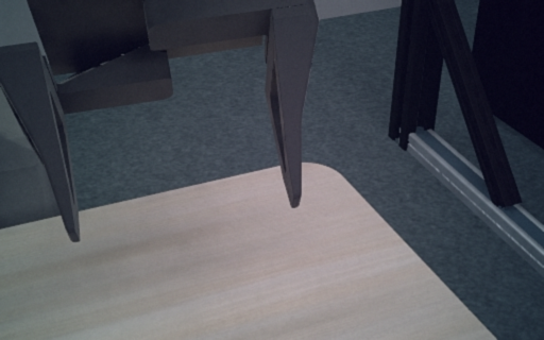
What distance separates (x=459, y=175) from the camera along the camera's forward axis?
5.550 ft

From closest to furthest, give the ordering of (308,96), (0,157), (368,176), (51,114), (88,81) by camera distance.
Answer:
(51,114), (88,81), (0,157), (368,176), (308,96)

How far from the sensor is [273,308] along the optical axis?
0.48 metres

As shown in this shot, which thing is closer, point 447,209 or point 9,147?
point 9,147

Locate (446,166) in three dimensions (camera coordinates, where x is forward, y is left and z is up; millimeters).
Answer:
(1721, -337, 7)

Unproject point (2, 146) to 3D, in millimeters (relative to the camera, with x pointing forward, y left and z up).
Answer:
(1099, 332, 29)

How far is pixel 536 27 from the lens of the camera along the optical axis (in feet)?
5.70

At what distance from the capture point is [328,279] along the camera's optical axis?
1.663ft

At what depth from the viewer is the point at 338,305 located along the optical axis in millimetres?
488

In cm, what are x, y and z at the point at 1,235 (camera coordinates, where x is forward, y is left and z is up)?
(53.7, 16.3, -3.9)

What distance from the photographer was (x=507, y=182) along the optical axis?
160.7 centimetres

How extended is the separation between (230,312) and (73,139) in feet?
4.72

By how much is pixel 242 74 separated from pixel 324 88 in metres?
0.20

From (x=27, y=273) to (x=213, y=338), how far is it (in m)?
0.12

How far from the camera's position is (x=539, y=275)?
150.5cm

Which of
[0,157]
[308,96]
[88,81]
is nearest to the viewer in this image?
[88,81]

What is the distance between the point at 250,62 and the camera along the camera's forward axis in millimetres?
2189

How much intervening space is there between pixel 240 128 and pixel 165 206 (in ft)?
4.44

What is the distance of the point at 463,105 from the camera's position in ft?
5.38

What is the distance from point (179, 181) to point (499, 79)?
716 mm

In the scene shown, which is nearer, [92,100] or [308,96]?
[92,100]

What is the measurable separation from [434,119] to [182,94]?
1.907 feet
